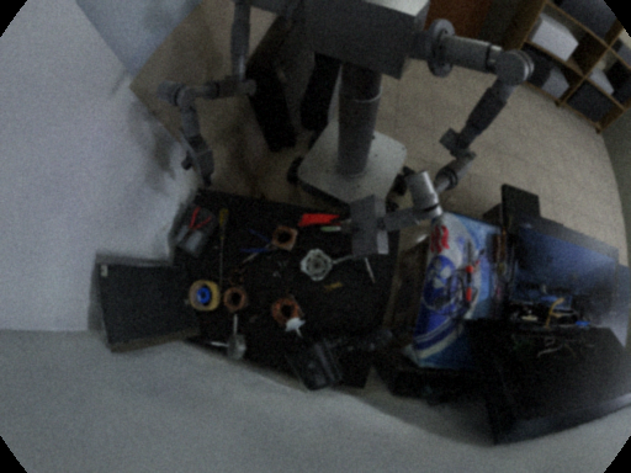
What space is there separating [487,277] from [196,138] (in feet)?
3.405

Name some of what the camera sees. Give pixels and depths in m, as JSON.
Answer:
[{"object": "blue white printed panel", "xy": [447, 250], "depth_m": 0.806}, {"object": "copper stator", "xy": [275, 307], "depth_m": 0.725}, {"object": "dark grey panel", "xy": [125, 312], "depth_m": 0.542}, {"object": "grey motor end housing", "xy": [319, 253], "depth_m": 0.798}, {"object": "yellow black screwdriver", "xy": [224, 222], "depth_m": 0.833}]

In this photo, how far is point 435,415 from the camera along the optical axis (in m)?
0.558

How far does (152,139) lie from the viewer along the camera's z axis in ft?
2.144

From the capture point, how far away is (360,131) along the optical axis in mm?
946

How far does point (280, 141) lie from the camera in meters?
1.616

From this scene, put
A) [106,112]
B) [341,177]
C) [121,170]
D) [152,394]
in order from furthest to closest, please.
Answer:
1. [341,177]
2. [121,170]
3. [106,112]
4. [152,394]

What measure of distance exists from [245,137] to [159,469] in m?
1.419

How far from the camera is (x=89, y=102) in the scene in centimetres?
38.4

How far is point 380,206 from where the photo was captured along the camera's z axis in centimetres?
62.8

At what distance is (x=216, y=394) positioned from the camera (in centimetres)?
48.1

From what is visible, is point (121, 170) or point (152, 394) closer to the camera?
point (152, 394)

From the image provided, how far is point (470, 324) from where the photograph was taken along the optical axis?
2.284ft

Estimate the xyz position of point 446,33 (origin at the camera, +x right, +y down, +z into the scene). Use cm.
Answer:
(31.9, -49.3, 42.9)

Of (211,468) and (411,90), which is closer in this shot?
(211,468)

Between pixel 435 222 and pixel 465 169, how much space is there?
1.016ft

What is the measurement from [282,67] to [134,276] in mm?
1187

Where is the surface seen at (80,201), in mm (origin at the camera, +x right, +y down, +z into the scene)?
(-580, -87, 443)
